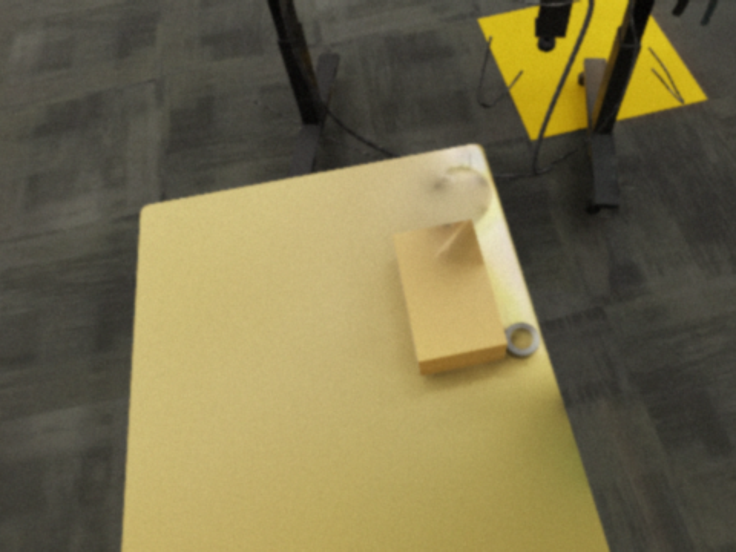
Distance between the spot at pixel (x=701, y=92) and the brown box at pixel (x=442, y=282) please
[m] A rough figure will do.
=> 1.5
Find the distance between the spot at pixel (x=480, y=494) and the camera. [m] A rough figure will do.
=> 0.7
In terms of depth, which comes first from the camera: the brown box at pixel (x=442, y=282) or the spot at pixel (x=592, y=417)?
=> brown box at pixel (x=442, y=282)
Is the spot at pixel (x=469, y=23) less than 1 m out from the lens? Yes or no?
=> No
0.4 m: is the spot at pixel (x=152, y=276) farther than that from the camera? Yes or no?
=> Yes
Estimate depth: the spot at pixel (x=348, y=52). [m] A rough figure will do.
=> 2.1
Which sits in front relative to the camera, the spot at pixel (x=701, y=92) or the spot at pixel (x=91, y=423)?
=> spot at pixel (x=91, y=423)
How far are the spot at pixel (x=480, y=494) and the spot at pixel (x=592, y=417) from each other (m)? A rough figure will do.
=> 0.8
